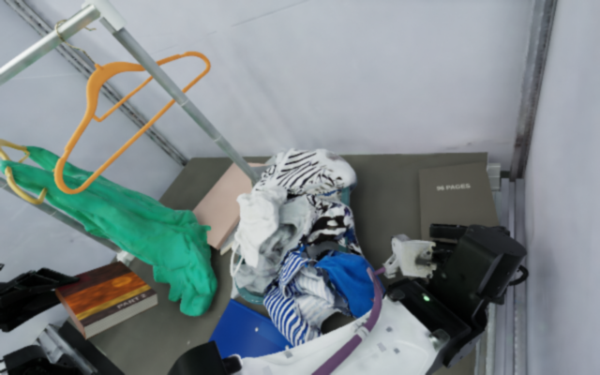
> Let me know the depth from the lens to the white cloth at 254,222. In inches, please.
About 20.9 inches
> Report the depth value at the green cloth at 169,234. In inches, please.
About 29.2 inches
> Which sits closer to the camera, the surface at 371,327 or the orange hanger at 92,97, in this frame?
The surface at 371,327
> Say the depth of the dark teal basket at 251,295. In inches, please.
About 21.1 inches
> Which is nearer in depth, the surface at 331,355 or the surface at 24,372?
The surface at 331,355
